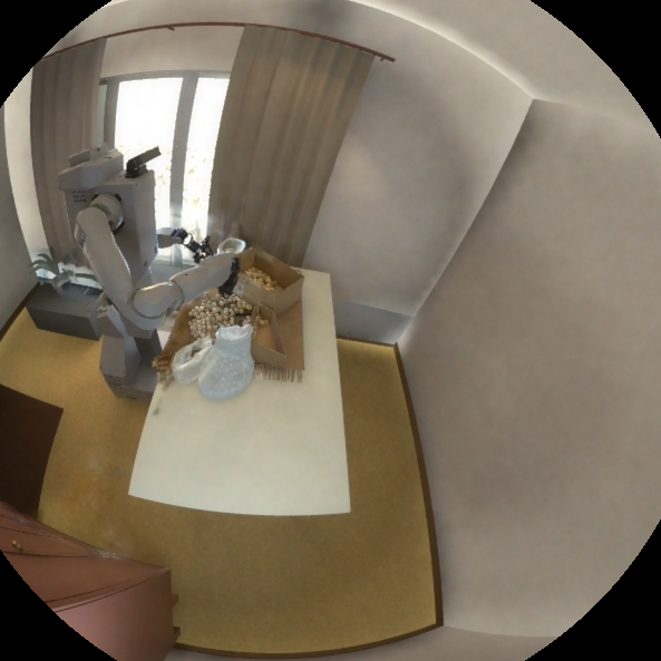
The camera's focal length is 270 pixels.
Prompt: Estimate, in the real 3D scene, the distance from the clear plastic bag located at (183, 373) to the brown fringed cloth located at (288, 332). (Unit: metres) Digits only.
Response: 0.57

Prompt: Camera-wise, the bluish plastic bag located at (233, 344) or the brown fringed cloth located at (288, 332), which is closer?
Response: bluish plastic bag

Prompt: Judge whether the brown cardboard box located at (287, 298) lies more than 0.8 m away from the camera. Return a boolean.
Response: True

